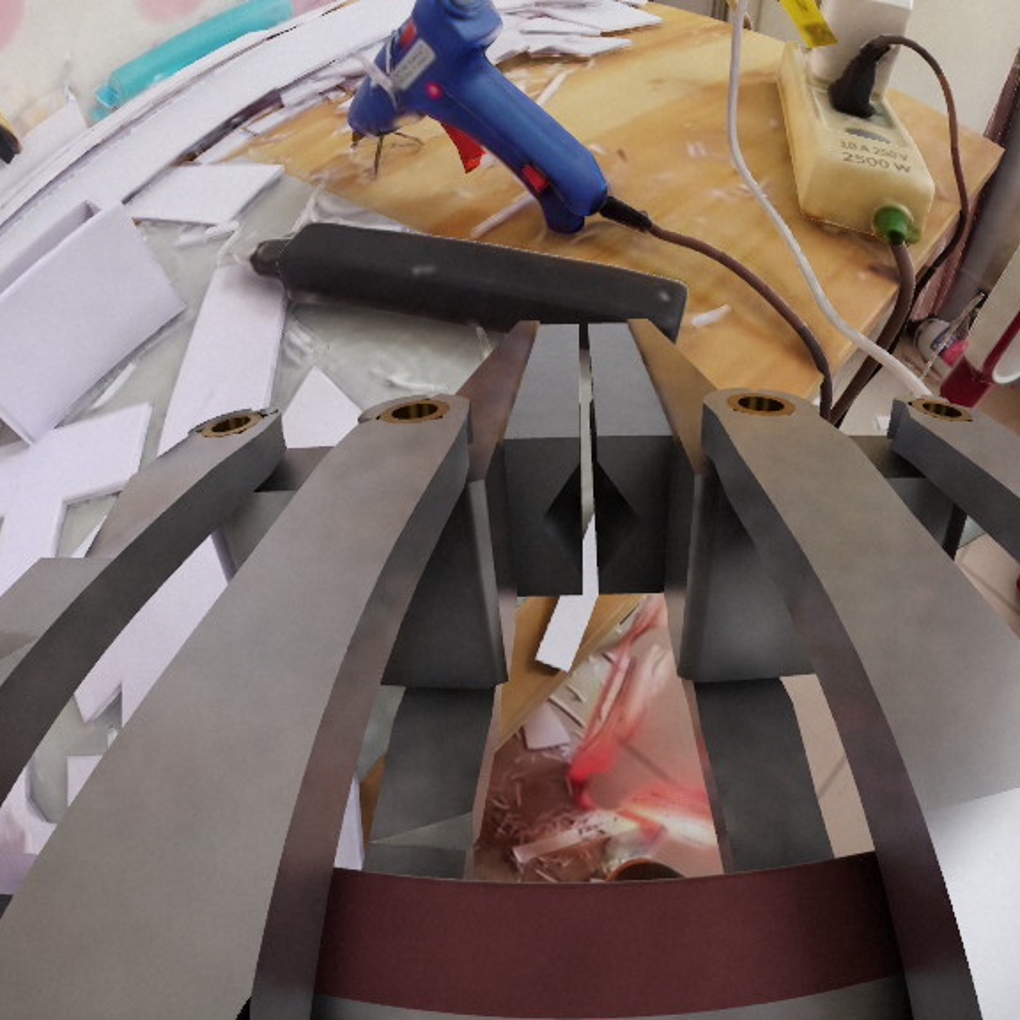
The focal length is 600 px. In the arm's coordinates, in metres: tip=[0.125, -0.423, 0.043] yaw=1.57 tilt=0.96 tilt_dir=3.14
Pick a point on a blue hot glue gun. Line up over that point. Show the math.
Blue hot glue gun: pixel (466, 96)
Where the gripper would land: (586, 492)
Offset right in the picture ≈ -0.039 m
Offset up in the picture ≈ 0.136 m
Picture right, in the arm's axes = (cos(yaw), sin(yaw)) = (cos(1.57), sin(1.57)) = (0.001, 1.000)
Picture up, in the arm's axes = (-sin(yaw), cos(yaw)) = (-1.000, 0.001)
Move = offset right × picture right + offset up × picture up = -0.039 × (0.001, 1.000) + 0.136 × (-1.000, 0.001) = (-0.136, -0.039) m
Goal = tip + move = (0.125, -0.423) + (-0.136, -0.039) = (-0.011, -0.462) m
Length of the move = √((-0.136)² + (-0.039)²) = 0.141 m
Already lined up (within 0.02 m)? 0.141 ≥ 0.02, so no
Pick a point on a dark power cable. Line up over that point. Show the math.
Dark power cable: pixel (820, 362)
Where the gripper would land: (586, 492)
Offset right in the picture ≈ 0.077 m
Offset up in the picture ≈ 0.047 m
Picture right, in the arm's axes = (cos(yaw), sin(yaw)) = (cos(1.57), sin(1.57)) = (0.001, 1.000)
Picture up, in the arm's axes = (-sin(yaw), cos(yaw)) = (-1.000, 0.001)
Move = offset right × picture right + offset up × picture up = 0.077 × (0.001, 1.000) + 0.047 × (-1.000, 0.001) = (-0.047, 0.077) m
Goal = tip + move = (0.125, -0.423) + (-0.047, 0.077) = (0.078, -0.346) m
Length of the move = √((-0.047)² + 0.077²) = 0.090 m
Already lined up (within 0.02 m)? 0.090 ≥ 0.02, so no
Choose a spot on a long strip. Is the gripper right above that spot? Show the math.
Long strip: pixel (9, 206)
Where the gripper would land: (586, 492)
Offset right in the picture ≈ -0.350 m
Offset up in the picture ≈ 0.196 m
Picture right, in the arm's axes = (cos(yaw), sin(yaw)) = (cos(1.57), sin(1.57)) = (0.001, 1.000)
Picture up, in the arm's axes = (-sin(yaw), cos(yaw)) = (-1.000, 0.001)
Move = offset right × picture right + offset up × picture up = -0.350 × (0.001, 1.000) + 0.196 × (-1.000, 0.001) = (-0.196, -0.350) m
Goal = tip + move = (0.125, -0.423) + (-0.196, -0.350) = (-0.071, -0.773) m
Length of the move = √((-0.196)² + (-0.350)²) = 0.401 m
Lined up (within 0.02 m)? 0.401 ≥ 0.02, so no
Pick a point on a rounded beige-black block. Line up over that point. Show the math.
Rounded beige-black block: pixel (6, 151)
Where the gripper would land: (586, 492)
Offset right in the picture ≈ -0.373 m
Offset up in the picture ≈ 0.237 m
Picture right, in the arm's axes = (cos(yaw), sin(yaw)) = (cos(1.57), sin(1.57)) = (0.001, 1.000)
Picture up, in the arm's axes = (-sin(yaw), cos(yaw)) = (-1.000, 0.001)
Move = offset right × picture right + offset up × picture up = -0.373 × (0.001, 1.000) + 0.237 × (-1.000, 0.001) = (-0.237, -0.373) m
Goal = tip + move = (0.125, -0.423) + (-0.237, -0.373) = (-0.112, -0.796) m
Length of the move = √((-0.237)² + (-0.373)²) = 0.442 m
Already lined up (within 0.02 m)? 0.442 ≥ 0.02, so no
